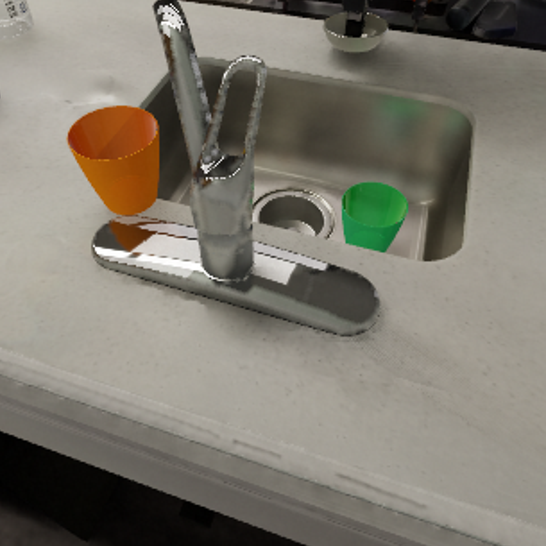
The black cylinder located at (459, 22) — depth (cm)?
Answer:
70.6 centimeters
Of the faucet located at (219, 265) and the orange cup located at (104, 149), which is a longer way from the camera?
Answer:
the orange cup
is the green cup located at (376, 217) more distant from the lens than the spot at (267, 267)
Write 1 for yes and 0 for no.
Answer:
1
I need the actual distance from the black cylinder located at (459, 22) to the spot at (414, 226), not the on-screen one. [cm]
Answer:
31.6 centimeters
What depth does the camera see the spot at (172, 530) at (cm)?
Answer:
109.3 centimeters
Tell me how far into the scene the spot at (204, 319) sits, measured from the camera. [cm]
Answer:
39.1 centimeters
